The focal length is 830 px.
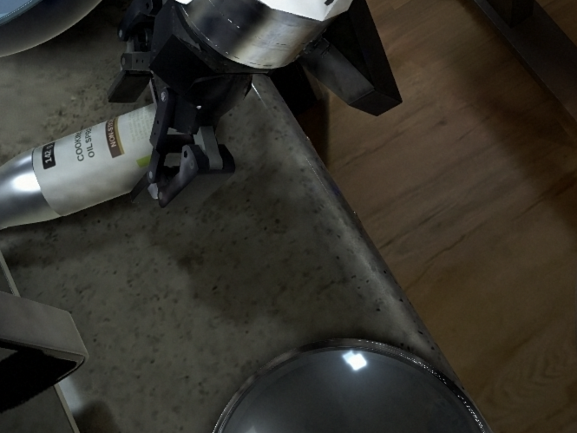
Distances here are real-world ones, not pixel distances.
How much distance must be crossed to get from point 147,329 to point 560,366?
93.4 cm

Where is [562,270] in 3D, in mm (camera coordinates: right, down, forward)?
(451, 88, 1366)

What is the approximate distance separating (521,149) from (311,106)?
0.381 metres

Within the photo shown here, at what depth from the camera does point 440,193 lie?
144.2cm

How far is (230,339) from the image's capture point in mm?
564

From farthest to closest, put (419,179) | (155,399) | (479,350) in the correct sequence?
(419,179)
(479,350)
(155,399)

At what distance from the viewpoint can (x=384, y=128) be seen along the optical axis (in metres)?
1.494

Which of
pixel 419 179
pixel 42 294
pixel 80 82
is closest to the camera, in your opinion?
pixel 42 294

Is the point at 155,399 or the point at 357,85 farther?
the point at 155,399

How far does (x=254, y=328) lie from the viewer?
22.16 inches

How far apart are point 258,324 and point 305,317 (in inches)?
1.31

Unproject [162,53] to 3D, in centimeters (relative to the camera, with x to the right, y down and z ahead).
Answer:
(-7.1, -9.2, 46.7)

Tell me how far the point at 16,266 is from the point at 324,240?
231 millimetres

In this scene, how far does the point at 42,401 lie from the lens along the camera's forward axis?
504 mm

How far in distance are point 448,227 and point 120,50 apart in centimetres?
89.2

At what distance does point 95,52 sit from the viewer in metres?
0.647

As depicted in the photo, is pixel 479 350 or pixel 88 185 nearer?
pixel 88 185

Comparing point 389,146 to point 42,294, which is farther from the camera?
point 389,146

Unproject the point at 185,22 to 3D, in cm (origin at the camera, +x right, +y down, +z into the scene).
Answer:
(-5.5, -10.4, 44.3)

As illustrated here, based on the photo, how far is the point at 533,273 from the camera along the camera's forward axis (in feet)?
4.508

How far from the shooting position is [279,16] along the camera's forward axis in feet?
1.331

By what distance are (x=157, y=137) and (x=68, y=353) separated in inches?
5.60

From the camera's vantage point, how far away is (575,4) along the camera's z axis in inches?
58.19
